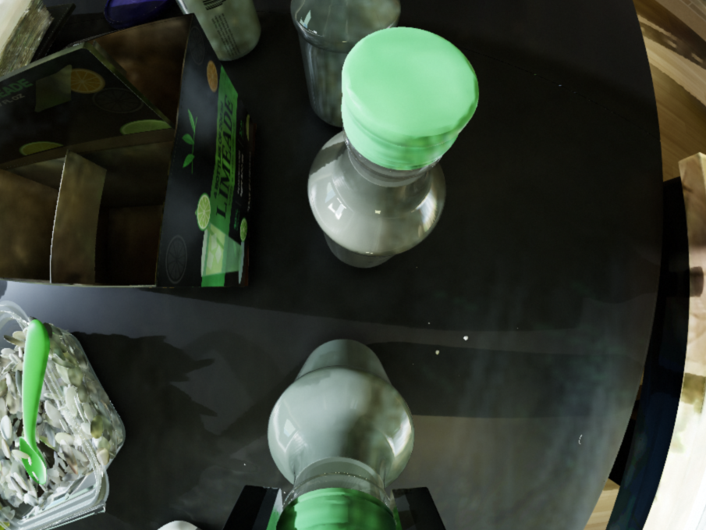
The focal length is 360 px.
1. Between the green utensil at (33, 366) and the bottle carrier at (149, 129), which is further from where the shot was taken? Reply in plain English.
It would be the green utensil.
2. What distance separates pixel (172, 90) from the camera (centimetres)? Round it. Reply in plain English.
Pixel (172, 90) sits about 17 centimeters away.
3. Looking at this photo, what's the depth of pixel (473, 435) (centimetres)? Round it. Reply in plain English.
21 centimeters.
